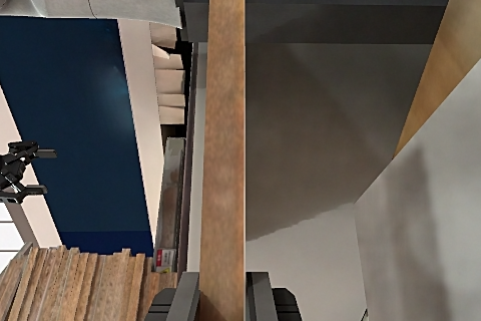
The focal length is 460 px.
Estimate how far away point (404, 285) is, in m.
0.286
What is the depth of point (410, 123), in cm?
51.3
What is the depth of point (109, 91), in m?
1.473
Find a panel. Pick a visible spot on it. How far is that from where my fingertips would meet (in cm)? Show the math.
Where the fingertips would meet: at (224, 313), depth ≈ 13.6 cm
Panel: at (217, 320), depth ≈ 12.3 cm
Forward = object depth - fingertip depth = 12.3 - 13.6 = -1.3 cm
Right of the fingertips ≈ -0.2 cm
Down from the fingertips ≈ -0.3 cm
Straight-line distance = √(forward² + right² + down²) = √((-1.3)² + (-0.2)² + (-0.3)²) = 1.3 cm
